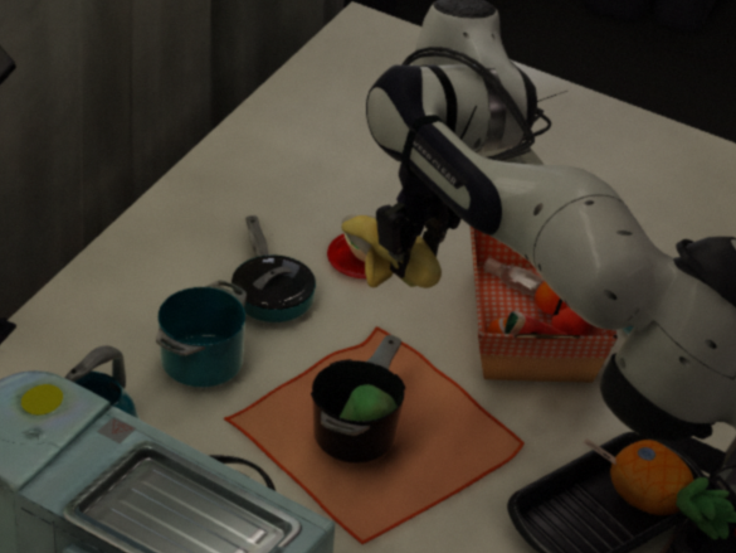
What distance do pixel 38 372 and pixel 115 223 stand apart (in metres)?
0.566

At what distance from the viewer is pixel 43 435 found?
2708 millimetres

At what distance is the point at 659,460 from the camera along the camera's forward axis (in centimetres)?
291.1

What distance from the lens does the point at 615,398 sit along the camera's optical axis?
2328mm

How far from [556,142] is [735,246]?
1.231 metres

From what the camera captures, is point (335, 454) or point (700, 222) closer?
point (335, 454)

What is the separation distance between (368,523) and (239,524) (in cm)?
31.2

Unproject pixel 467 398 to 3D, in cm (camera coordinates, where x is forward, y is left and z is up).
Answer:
(309.0, -12.9, -15.9)

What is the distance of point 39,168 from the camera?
3.288m

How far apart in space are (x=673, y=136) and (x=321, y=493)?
0.916 meters

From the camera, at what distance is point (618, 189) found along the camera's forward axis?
3437mm

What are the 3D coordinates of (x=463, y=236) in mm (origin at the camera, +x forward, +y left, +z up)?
(3341, -134, 57)

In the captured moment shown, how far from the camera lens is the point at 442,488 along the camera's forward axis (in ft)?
9.728

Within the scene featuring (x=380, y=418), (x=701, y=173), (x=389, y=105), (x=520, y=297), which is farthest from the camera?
(x=701, y=173)

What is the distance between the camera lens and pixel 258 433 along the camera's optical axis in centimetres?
302.1

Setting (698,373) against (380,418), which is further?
(380,418)

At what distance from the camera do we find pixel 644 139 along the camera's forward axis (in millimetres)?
3531
